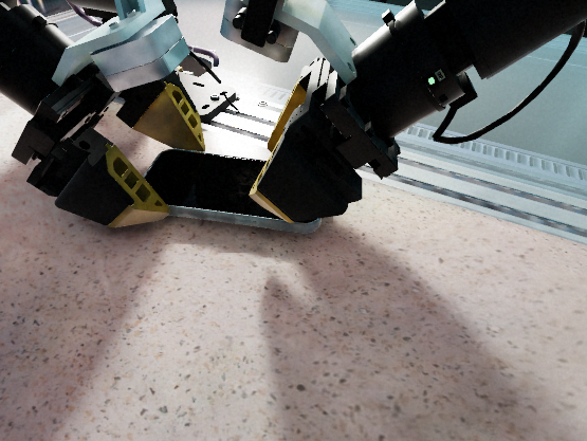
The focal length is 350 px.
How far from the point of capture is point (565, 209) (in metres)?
0.303

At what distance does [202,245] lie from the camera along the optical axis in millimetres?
253

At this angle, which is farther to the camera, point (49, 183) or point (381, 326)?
point (49, 183)

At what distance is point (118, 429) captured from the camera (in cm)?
16.7

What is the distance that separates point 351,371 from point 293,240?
0.103 meters

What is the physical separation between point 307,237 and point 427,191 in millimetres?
124

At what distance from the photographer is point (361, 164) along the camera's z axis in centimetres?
19.7

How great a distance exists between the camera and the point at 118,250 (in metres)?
0.246

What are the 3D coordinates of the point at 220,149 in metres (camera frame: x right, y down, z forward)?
(-0.071, -0.068, 0.341)

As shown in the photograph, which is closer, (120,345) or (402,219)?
(120,345)

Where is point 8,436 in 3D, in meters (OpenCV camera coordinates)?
(-0.135, 0.103, 0.162)

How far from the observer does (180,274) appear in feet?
0.768

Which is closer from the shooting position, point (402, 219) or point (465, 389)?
point (465, 389)

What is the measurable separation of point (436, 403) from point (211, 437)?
4.64 inches

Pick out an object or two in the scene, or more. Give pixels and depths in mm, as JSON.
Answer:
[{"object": "light blue phone case", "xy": [269, 223], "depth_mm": 261}]

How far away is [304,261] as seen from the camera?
248mm

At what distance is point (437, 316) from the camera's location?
0.221 metres

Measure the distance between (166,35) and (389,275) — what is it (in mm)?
203
